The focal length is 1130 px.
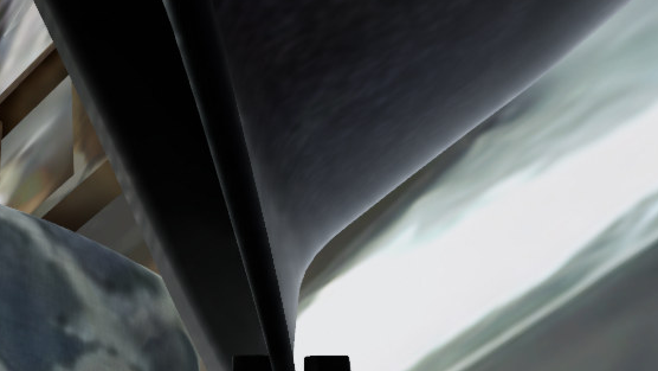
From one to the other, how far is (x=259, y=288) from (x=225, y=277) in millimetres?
141

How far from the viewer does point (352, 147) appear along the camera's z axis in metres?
0.14

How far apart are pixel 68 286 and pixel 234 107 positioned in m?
0.57

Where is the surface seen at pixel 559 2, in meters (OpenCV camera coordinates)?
(0.029, -0.023, 0.146)

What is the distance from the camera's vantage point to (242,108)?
114mm

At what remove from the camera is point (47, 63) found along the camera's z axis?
906 mm

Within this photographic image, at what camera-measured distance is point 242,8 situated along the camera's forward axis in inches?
4.20

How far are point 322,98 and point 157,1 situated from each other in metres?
0.15

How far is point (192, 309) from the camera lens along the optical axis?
0.859 ft

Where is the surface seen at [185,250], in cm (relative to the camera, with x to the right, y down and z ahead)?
(-3.4, 1.5, 26.6)

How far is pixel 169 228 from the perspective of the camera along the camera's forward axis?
274 millimetres

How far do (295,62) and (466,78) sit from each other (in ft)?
0.12

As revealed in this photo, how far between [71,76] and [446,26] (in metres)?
0.19

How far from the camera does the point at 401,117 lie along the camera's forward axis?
0.471 feet

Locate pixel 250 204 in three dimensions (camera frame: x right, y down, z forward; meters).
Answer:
(-0.006, 0.002, 0.092)

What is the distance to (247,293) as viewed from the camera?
0.22 meters

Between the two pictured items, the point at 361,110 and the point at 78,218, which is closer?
the point at 361,110

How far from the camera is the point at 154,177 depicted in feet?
0.92

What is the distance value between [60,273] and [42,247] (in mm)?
19
